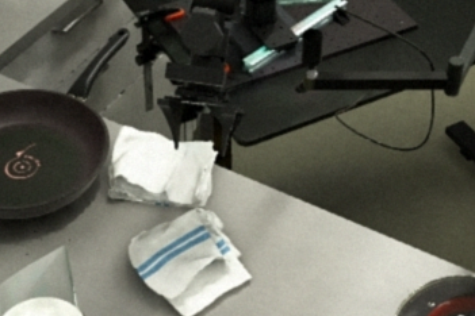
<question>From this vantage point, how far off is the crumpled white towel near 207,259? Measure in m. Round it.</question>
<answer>approximately 1.8 metres</answer>
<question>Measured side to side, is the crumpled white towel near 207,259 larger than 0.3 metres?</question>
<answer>no</answer>
